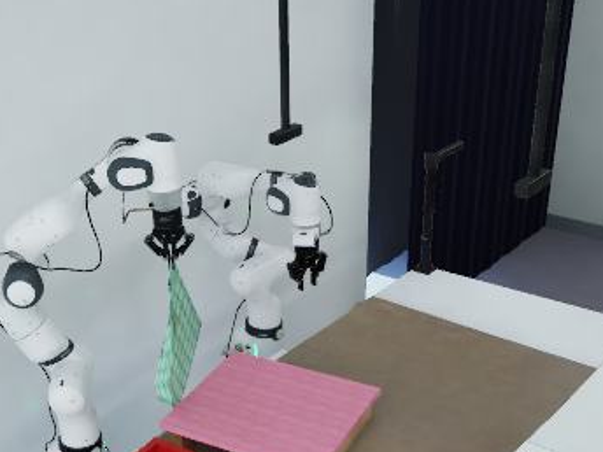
Calculate the distance from the pink platform at x=281, y=426 to the spot at pixel x=234, y=179. Use a full sentence. Answer: A string stretched from the pink platform at x=281, y=426 to the spot at pixel x=234, y=179 would measure 2.7 ft.
The spot at pixel x=234, y=179 or the pink platform at x=281, y=426: which one is nearer the camera? Use a full sentence. Answer: The nearer to the camera, of the spot at pixel x=234, y=179 and the pink platform at x=281, y=426, is the pink platform at x=281, y=426.
How far does the camera sit from the spot at pixel x=158, y=184? Use a full sentence. Answer: The camera's distance to the spot at pixel x=158, y=184 comes out to 7.1 ft.
distance camera the spot at pixel x=291, y=442
Use a full sentence. Answer: The spot at pixel x=291, y=442 has a depth from the camera of 7.8 ft.
Find the distance between the spot at pixel x=283, y=107 and the camera. Use a full sentence. Answer: Along the camera's viewing axis, the spot at pixel x=283, y=107 is 7.0 ft out.
How far is the spot at pixel x=347, y=389 from where the picture was taken? Use a full sentence. Answer: Relative to the camera, the spot at pixel x=347, y=389 sits at a depth of 8.5 ft.
the spot at pixel x=532, y=410 or the spot at pixel x=49, y=328 nearer to camera
Use a full sentence. Answer: Of the spot at pixel x=532, y=410 and the spot at pixel x=49, y=328, nearest the camera position is the spot at pixel x=49, y=328.
